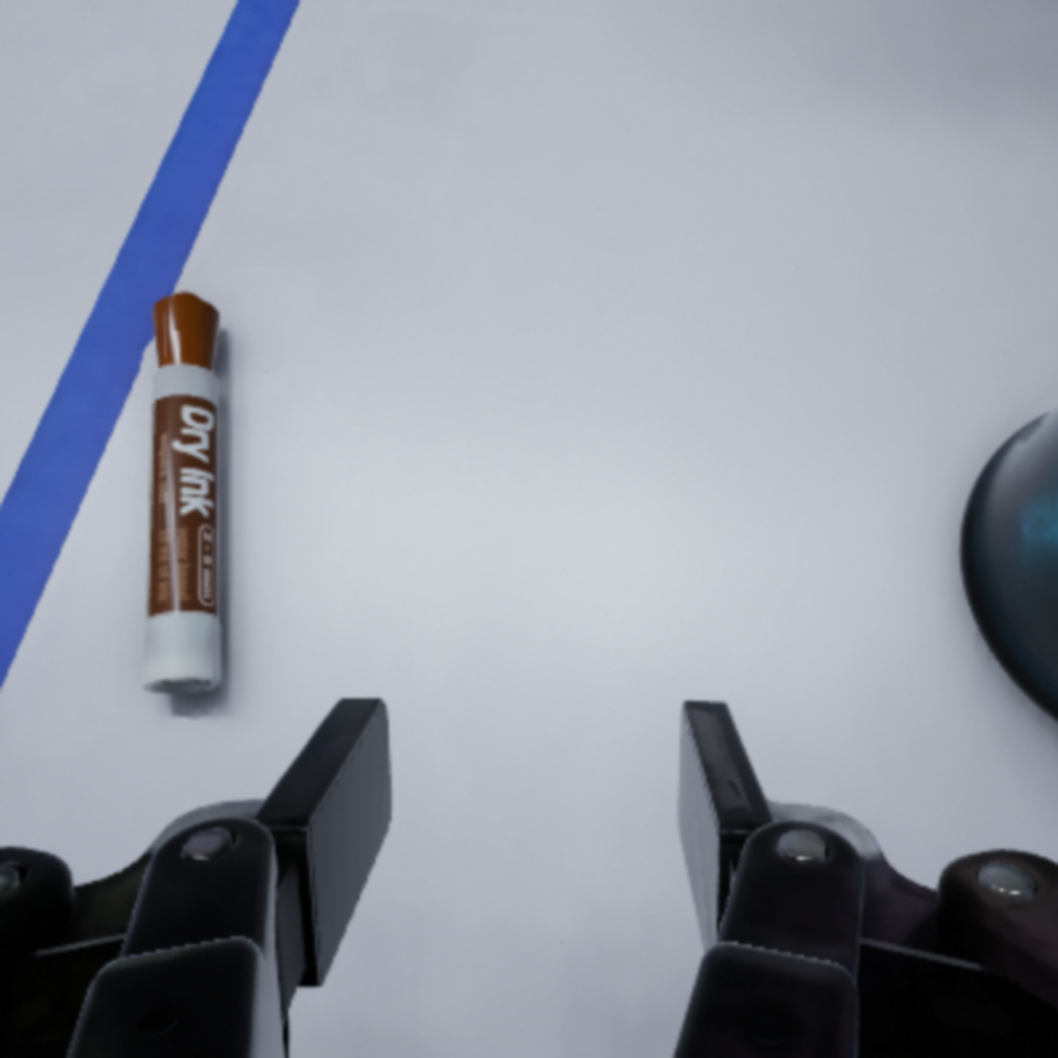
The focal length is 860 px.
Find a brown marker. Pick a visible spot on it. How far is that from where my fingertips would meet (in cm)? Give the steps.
Where the fingertips would meet: pixel (535, 757), depth ≈ 13.7 cm
Brown marker: pixel (173, 585), depth ≈ 22.2 cm
Forward = object depth − fingertip depth = 22.2 − 13.7 = 8.5 cm
Right of the fingertips ≈ -9.9 cm
Down from the fingertips ≈ -2.2 cm
Distance = √(forward² + right² + down²) = √(8.5² + (-9.9)² + (-2.2)²) = 13.2 cm
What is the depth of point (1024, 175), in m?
0.282
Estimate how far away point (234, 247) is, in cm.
28.2
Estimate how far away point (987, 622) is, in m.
0.222
